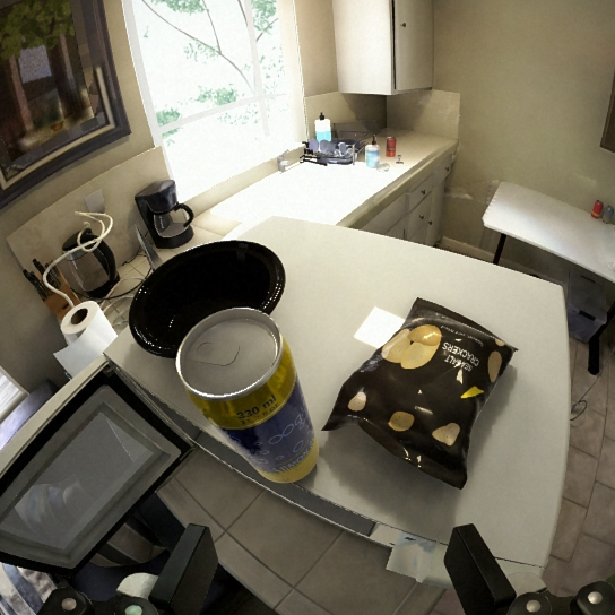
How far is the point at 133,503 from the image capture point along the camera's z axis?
1.429 feet

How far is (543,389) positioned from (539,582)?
255 mm

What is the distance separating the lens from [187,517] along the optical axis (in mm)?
452

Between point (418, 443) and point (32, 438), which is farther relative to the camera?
point (32, 438)

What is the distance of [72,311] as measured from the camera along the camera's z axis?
0.46m

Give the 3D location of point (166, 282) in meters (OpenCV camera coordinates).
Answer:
(-0.175, -0.032, 0.363)

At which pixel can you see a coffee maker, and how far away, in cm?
(155,193), 95.0 cm

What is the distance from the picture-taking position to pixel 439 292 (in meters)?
0.35

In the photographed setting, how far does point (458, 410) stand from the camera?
194 millimetres

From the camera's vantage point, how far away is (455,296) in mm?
342

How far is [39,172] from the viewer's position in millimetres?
680

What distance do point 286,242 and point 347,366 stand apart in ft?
0.78

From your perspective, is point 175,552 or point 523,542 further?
point 523,542

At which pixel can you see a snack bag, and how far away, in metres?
[447, 364], 0.226 metres

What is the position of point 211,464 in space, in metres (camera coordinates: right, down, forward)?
(-0.187, 0.298, 0.532)

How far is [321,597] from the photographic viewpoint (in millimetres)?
342

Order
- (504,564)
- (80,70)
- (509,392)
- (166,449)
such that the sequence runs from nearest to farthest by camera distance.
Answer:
(504,564), (509,392), (166,449), (80,70)

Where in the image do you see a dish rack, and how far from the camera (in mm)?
(335, 149), 1467 mm

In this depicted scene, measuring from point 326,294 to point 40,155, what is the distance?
40.90 inches

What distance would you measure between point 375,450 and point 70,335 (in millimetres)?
486
